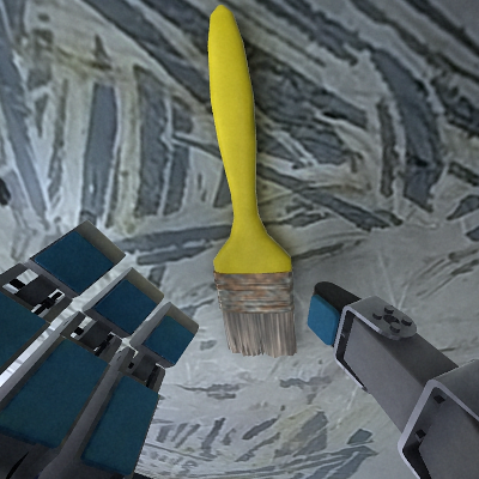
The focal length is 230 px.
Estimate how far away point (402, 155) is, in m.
0.122
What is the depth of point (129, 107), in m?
0.126
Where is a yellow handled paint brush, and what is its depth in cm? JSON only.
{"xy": [252, 325], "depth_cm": 16.4}
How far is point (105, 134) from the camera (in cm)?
13.4
